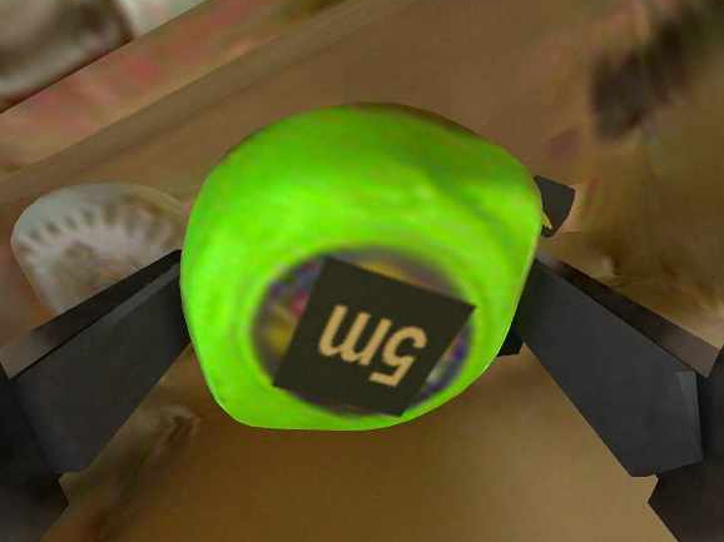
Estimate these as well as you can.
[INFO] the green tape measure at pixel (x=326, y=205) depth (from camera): 0.050 m
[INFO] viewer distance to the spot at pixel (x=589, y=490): 0.059 m
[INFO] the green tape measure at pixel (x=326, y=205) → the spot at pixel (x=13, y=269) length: 0.074 m
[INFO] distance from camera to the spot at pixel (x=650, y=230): 0.087 m
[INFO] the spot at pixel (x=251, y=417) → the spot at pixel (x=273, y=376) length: 0.013 m
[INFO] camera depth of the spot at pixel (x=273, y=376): 0.065 m
